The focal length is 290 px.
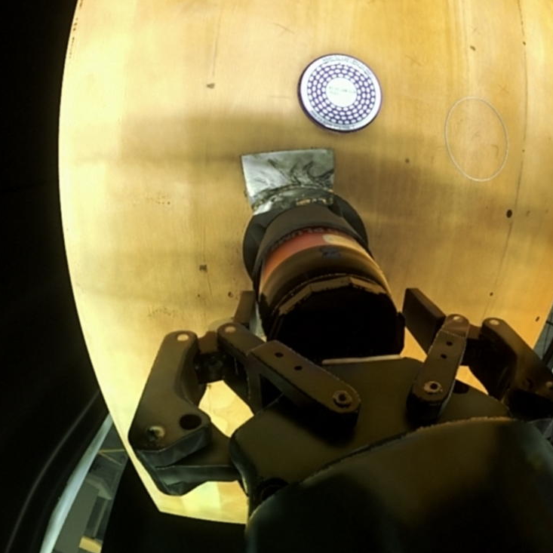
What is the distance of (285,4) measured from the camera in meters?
0.161

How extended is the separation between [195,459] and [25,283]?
1.648ft

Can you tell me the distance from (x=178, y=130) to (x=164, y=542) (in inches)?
31.12

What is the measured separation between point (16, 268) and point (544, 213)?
28.98 inches

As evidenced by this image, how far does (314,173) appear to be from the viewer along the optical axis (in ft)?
0.712

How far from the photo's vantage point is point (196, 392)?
98 mm

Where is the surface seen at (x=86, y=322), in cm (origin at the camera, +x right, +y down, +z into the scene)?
(-20.8, 5.1, 26.9)

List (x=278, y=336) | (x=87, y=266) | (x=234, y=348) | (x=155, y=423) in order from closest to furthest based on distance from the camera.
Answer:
(x=155, y=423) < (x=234, y=348) < (x=278, y=336) < (x=87, y=266)

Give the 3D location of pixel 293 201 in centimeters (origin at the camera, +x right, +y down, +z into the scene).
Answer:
(1.3, -5.8, 21.9)

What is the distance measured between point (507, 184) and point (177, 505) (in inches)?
29.34

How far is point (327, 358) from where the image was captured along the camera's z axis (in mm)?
129

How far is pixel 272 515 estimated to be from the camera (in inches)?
1.50

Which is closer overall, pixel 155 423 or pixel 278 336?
pixel 155 423

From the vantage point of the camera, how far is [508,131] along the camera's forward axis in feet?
0.639

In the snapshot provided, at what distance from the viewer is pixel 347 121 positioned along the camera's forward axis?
7.68 inches

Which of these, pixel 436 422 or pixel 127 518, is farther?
pixel 127 518

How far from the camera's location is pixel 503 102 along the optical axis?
184mm
